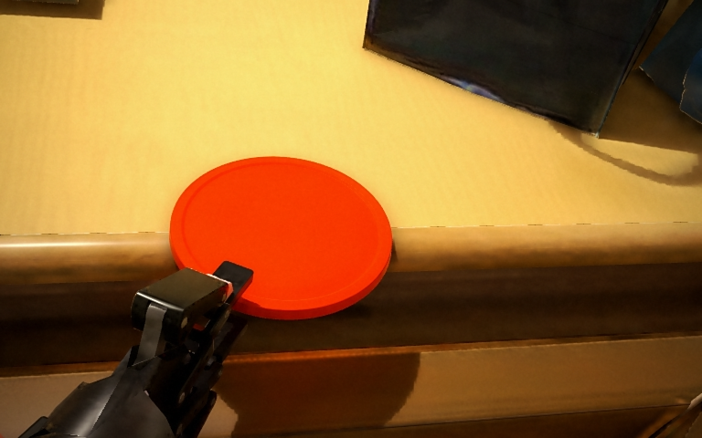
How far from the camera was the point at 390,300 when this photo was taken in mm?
596

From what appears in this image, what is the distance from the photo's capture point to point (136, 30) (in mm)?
712

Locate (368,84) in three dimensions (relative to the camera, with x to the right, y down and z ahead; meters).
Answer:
(0.017, -0.128, 0.700)

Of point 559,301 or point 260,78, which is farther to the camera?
point 260,78

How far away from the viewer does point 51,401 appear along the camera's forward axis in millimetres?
499

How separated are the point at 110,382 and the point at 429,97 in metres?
0.438

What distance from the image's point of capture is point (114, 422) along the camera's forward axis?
1.105 ft

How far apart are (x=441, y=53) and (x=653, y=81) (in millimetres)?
247

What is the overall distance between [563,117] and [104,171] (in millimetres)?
412

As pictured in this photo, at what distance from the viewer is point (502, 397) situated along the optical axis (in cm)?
55.4

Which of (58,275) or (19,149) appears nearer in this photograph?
(58,275)

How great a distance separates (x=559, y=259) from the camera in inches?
22.62

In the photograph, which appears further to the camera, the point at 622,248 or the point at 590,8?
the point at 590,8

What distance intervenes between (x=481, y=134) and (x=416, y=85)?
8.9 centimetres

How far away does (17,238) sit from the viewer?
49.3cm

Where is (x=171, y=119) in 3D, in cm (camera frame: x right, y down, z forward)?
(-14.9, -8.2, 61.4)

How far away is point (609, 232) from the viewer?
23.13 inches

